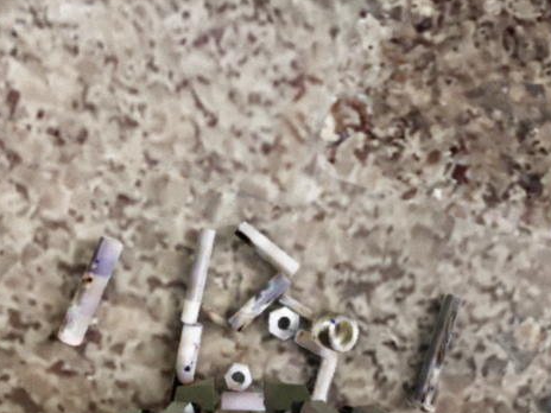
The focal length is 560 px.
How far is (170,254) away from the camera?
233 millimetres

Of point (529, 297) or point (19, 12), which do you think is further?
point (529, 297)

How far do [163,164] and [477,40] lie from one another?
14.6 cm

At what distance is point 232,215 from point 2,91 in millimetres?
109

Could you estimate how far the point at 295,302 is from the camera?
0.771 ft

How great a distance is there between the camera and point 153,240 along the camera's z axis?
0.233 metres

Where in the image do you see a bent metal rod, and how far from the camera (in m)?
(330,360), 0.234 m

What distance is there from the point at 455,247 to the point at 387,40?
0.308ft

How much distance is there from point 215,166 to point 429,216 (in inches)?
3.71

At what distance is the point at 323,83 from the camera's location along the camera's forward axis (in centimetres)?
24.1

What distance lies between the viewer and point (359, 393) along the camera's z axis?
0.792 ft

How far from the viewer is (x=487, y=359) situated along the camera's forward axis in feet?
0.812

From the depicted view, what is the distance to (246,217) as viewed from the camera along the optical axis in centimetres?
23.7

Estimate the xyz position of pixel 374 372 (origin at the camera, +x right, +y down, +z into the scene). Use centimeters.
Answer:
(4.2, 7.1, 24.2)

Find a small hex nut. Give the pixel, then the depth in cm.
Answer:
[235,386], 23.1 cm

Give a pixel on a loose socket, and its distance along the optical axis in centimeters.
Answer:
(336, 332), 23.6 centimeters

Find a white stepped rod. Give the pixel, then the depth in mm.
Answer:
(179, 376), 225 mm

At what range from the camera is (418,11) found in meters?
0.245

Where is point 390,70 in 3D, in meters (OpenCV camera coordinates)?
(0.049, -0.059, 0.244)
